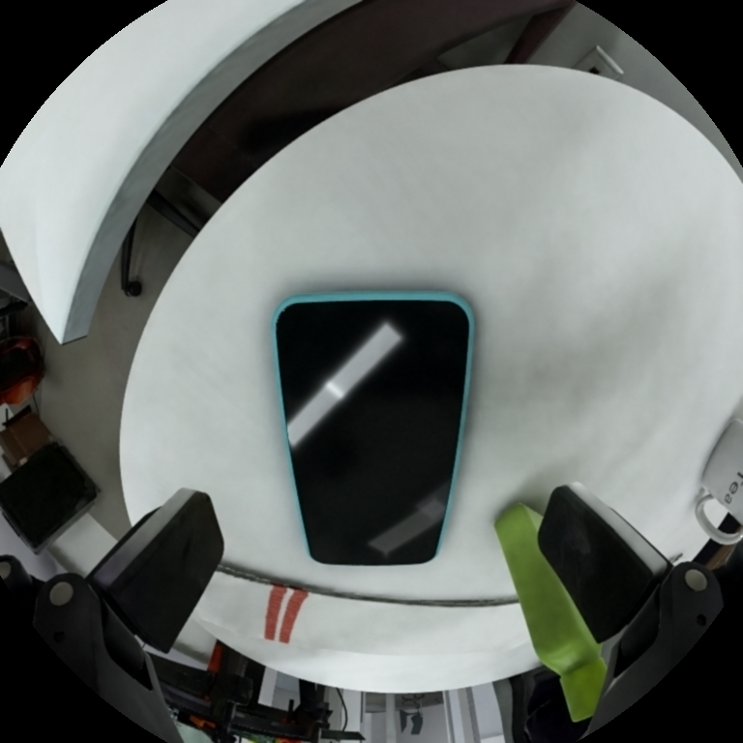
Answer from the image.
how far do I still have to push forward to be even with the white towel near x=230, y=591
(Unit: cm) 6.1 cm
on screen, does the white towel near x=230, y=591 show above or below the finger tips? below
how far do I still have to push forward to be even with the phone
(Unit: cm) 3.5 cm
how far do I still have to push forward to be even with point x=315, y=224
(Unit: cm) 3.3 cm
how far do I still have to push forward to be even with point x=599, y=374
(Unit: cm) 4.0 cm
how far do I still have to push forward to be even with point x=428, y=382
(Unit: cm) 3.0 cm
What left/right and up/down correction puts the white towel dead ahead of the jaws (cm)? left by 11.2 cm and down by 14.9 cm
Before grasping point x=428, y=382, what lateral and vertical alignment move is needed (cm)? right by 1.7 cm and up by 2.6 cm
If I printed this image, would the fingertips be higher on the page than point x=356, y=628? yes
